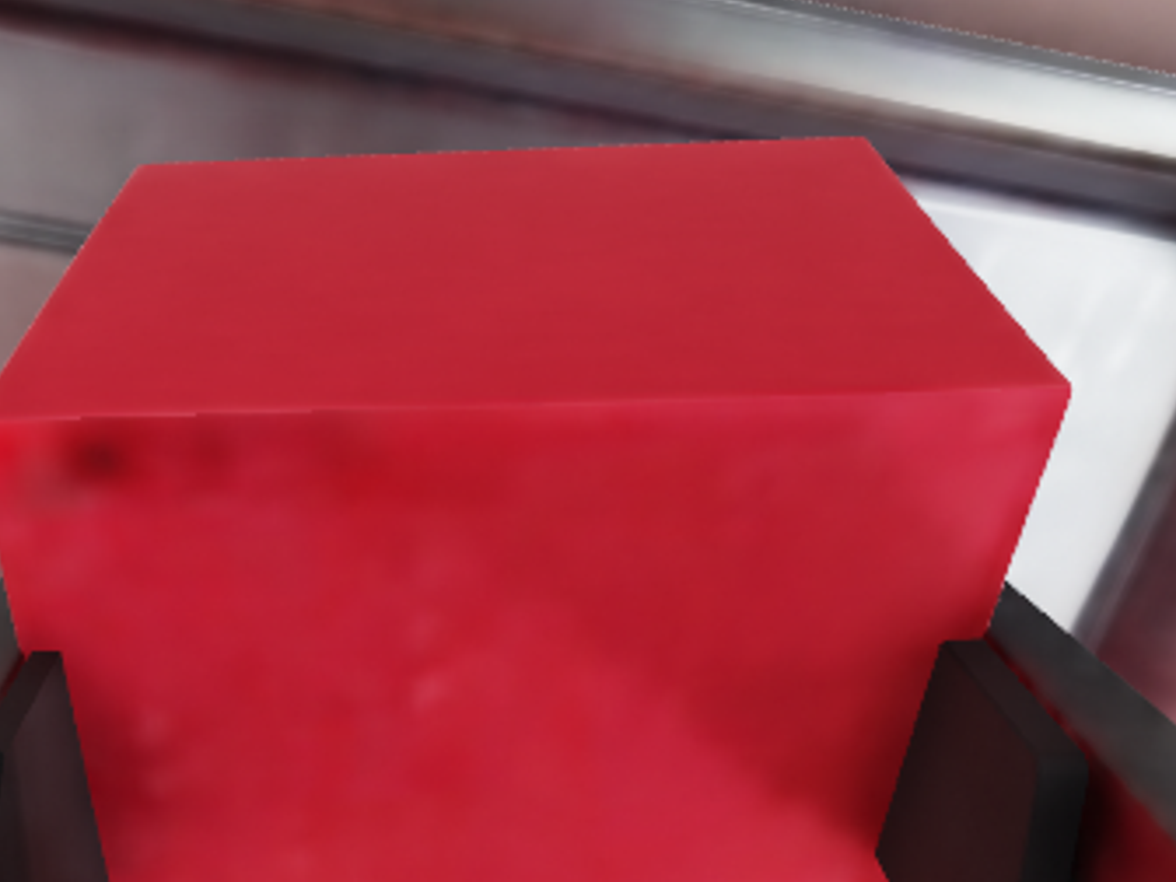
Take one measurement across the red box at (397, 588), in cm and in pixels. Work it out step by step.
Actual span ≈ 6.6 cm
Edges: (10, 604), (1011, 564)
Apparent span = √((1011 - 10)² + (604 - 564)²) = 1002 px
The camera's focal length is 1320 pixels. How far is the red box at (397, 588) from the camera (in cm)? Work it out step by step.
Distance = focal length × actual span / apparent span = 1320 × 6.6 / 1002 = 8.7 cm
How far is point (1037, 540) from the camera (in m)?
0.203
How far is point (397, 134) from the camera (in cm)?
17.2
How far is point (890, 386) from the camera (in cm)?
8.1
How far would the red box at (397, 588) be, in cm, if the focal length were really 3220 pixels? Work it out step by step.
Distance = focal length × actual span / apparent span = 3220 × 6.6 / 1002 = 21.2 cm
